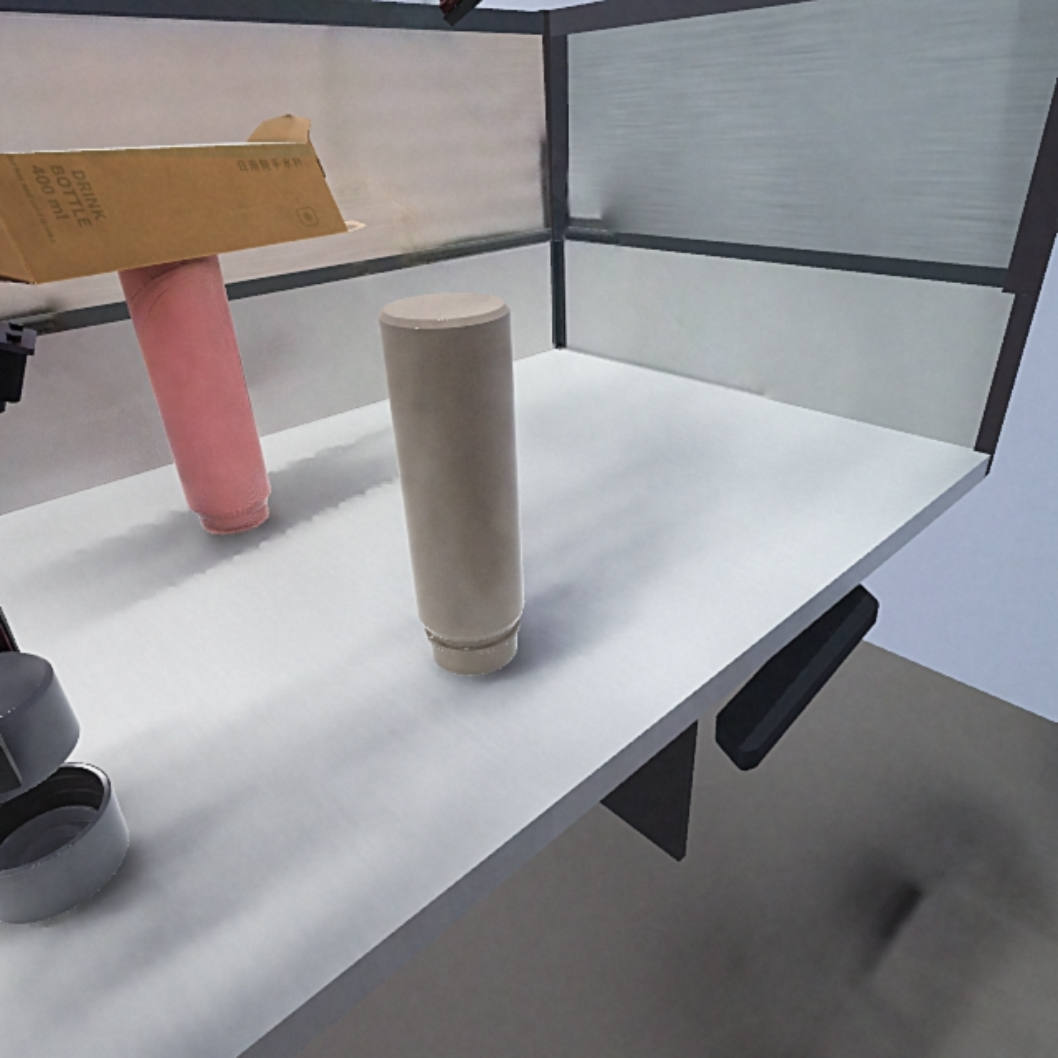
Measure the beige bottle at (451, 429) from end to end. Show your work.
Actual span ≈ 18.9 cm
Edge pixels: (443, 292), (467, 674)
Apparent span = √((467 - 443)² + (674 - 292)²) = 383 px
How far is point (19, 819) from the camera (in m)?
0.309
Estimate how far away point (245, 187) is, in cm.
47.5
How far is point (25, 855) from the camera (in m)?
0.298
